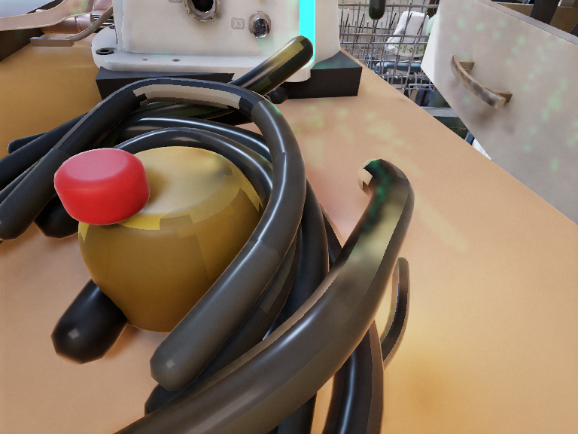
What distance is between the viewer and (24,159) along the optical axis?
15.6 centimetres

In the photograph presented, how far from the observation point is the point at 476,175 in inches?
7.99

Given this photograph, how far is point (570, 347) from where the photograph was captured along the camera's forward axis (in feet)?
0.39

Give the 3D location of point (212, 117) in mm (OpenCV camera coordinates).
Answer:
(-41, -53, 175)

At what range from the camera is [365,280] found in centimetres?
8.2

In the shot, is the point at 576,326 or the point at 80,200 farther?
the point at 576,326

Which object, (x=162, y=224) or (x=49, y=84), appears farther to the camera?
(x=49, y=84)

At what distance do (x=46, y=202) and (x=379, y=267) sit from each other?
0.12 metres

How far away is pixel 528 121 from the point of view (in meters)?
0.29

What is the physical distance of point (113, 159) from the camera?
0.09 metres

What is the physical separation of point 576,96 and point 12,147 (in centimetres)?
36.6

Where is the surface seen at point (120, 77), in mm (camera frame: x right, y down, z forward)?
(-119, -98, 232)

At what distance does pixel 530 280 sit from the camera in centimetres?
14.1

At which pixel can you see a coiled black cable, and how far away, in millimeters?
[264,249], 87 millimeters

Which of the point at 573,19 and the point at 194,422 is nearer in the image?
the point at 194,422

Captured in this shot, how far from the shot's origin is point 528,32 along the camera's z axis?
0.30 metres

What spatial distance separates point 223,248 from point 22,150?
13.0 centimetres

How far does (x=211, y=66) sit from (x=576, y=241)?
24.9 cm
